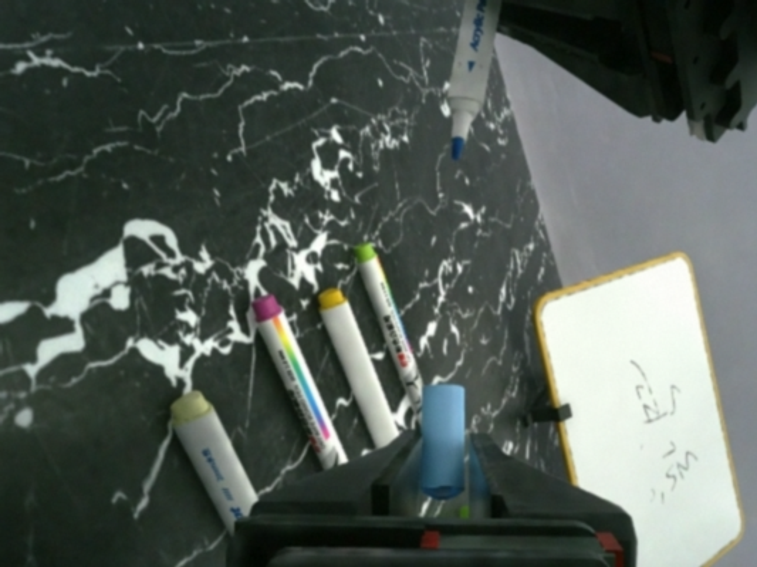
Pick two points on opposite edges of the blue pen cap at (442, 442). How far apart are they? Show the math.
Actual size ≈ 3.1 cm
Edges: (442, 385), (442, 499)
Size in pixels = 499 - 385 = 114 px
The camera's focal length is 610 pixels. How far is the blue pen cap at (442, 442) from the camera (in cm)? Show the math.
Distance = focal length × actual size / size in pixels = 610 × 3.1 / 114 = 16.6 cm
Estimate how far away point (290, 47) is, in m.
0.292
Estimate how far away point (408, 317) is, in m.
0.350
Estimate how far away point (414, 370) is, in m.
0.325
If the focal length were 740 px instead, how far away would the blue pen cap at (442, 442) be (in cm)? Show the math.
Distance = focal length × actual size / size in pixels = 740 × 3.1 / 114 = 20.1 cm
